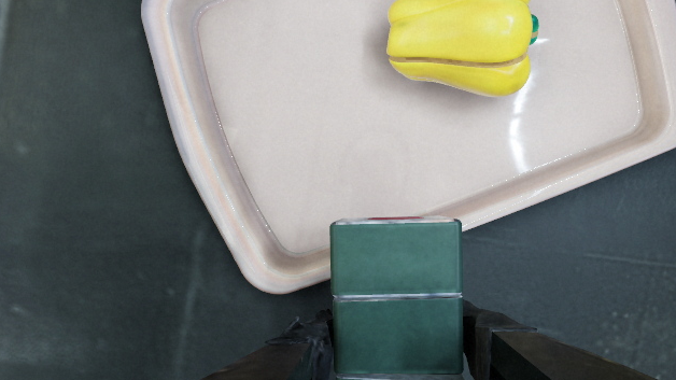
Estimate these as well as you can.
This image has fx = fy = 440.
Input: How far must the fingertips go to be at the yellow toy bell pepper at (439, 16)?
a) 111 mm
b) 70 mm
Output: a) 111 mm
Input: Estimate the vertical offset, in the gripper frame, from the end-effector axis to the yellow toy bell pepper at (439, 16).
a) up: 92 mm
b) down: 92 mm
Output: a) up: 92 mm
